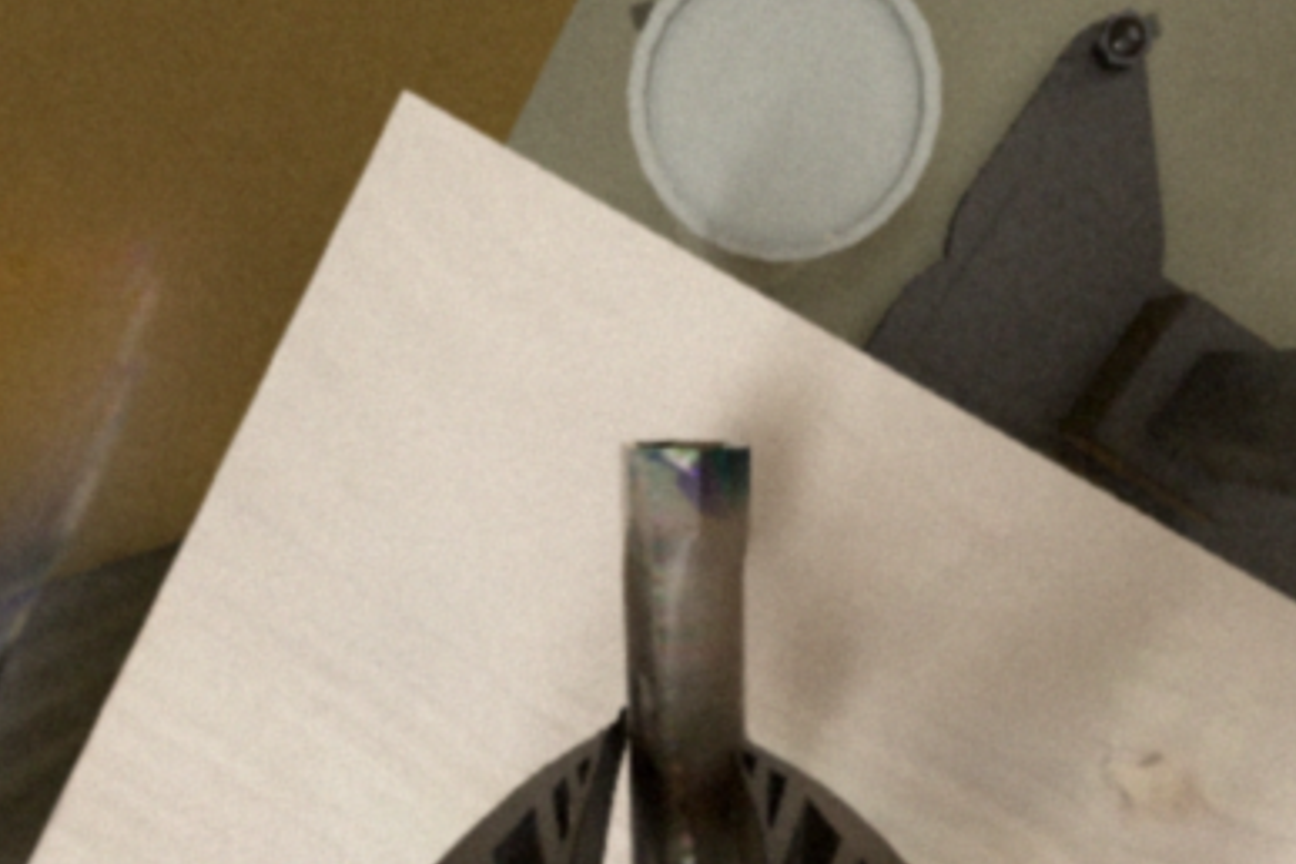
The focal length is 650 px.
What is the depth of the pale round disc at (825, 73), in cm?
48.2
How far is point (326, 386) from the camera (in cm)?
17.6
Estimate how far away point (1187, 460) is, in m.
0.784
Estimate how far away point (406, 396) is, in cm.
17.7
